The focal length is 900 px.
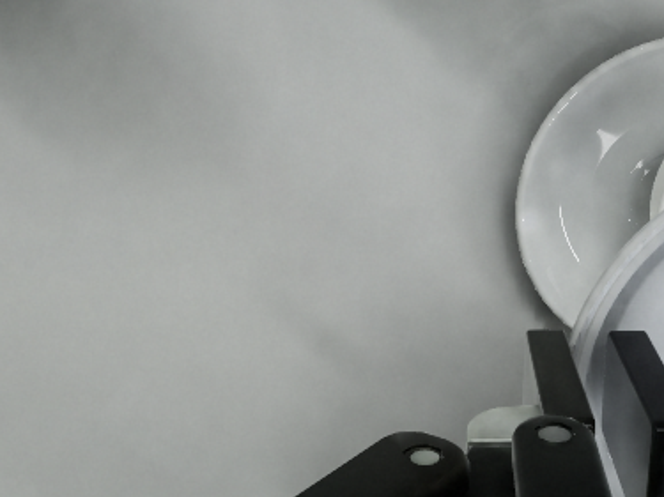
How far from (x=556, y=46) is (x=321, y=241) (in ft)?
0.373

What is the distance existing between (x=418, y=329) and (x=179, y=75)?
0.132 metres

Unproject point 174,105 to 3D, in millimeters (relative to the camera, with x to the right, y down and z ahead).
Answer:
(-57, -52, 337)

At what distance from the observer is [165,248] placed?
1.172 feet

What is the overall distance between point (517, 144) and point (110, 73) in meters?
0.150

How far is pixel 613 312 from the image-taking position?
0.168 m

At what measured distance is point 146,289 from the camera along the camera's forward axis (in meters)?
0.364

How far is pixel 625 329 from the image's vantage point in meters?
0.167

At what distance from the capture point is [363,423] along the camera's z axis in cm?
37.3

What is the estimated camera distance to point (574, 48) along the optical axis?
12.28 inches

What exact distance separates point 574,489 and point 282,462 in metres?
0.288

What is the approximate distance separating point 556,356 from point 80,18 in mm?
241

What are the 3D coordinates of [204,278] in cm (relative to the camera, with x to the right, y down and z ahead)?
(-4.9, 1.2, 35.9)

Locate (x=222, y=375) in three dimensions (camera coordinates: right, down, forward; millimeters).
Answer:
(-44, 52, 373)

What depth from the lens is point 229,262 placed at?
0.356m

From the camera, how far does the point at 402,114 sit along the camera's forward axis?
0.328 meters

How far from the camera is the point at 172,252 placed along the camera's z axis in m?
0.357

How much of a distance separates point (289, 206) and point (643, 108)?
135mm
